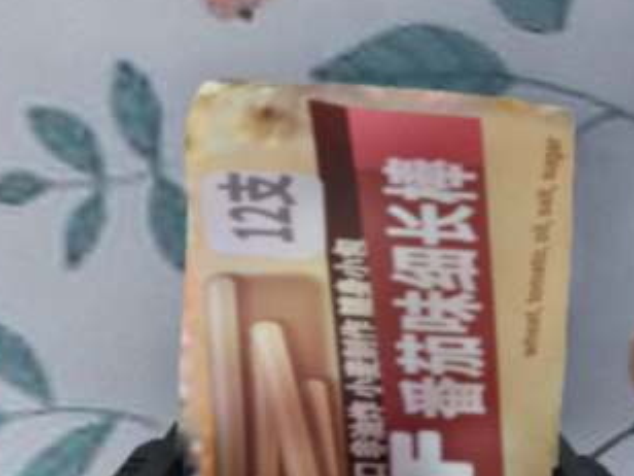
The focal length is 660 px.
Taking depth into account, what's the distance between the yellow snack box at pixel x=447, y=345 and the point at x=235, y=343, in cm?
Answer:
Around 3.9 cm.
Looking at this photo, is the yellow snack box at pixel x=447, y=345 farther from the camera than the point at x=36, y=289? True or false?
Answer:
False
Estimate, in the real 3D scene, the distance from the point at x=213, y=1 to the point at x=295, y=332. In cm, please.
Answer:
About 9.7 cm apart.
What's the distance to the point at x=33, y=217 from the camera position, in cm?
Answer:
18.1 cm.
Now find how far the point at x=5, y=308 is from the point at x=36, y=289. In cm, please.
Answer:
About 1.0 cm apart.
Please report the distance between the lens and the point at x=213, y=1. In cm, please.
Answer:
Roughly 17.3 cm.
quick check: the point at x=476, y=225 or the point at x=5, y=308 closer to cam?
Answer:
The point at x=476, y=225.
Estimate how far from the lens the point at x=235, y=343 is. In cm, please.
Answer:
12.1 cm, roughly.
